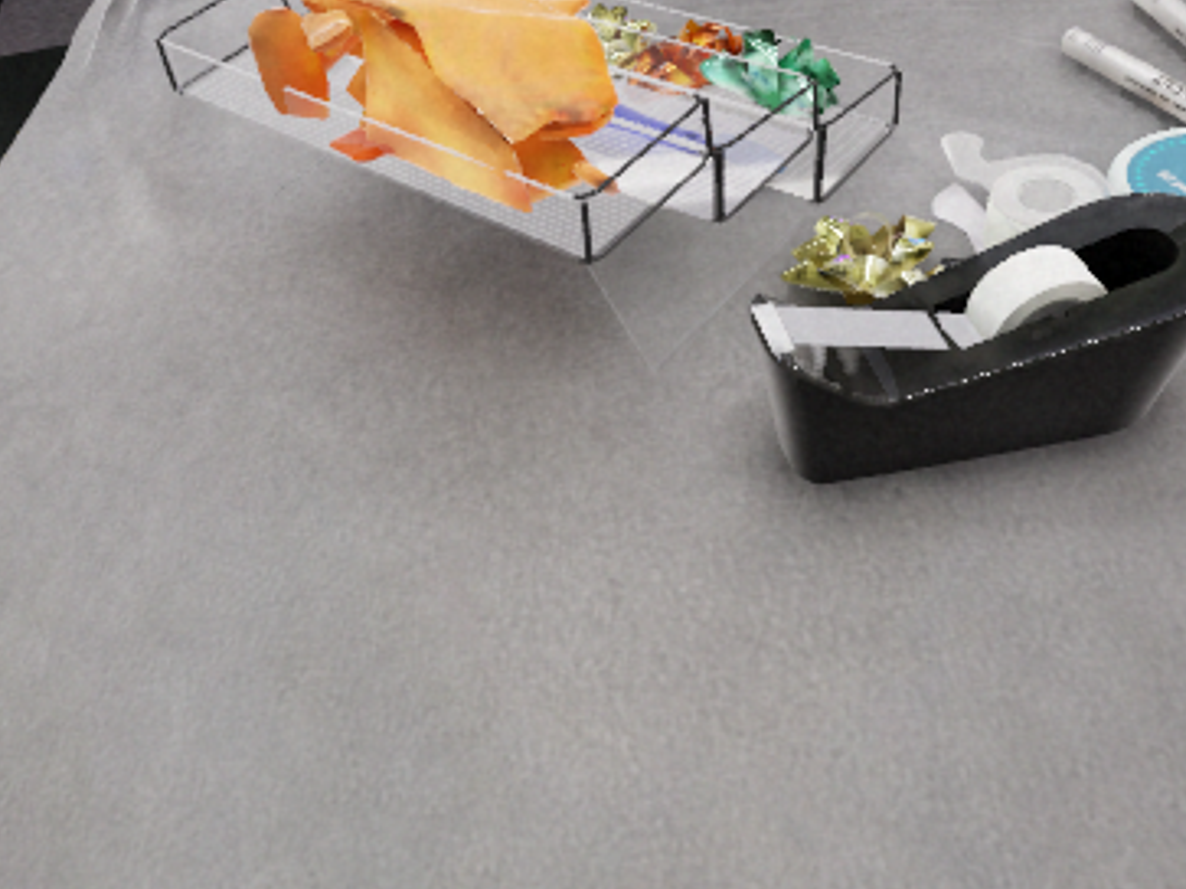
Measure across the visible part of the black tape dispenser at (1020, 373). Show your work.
Real size ~ 7.4 cm
Opposite edges: (985, 248), (1041, 447)
Size in the image = sqrt((1041 - 985)**2 + (447 - 248)**2) = 207 px
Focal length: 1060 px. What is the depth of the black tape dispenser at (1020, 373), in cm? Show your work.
Distance = focal length * real size / size in the image = 1060 * 7.4 / 207 = 37.9 cm
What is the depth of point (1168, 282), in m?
0.342
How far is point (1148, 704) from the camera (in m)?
0.316
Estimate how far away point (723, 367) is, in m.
0.433
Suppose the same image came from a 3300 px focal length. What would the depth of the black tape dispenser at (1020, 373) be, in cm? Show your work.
Distance = focal length * real size / size in the image = 3300 * 7.4 / 207 = 118.0 cm
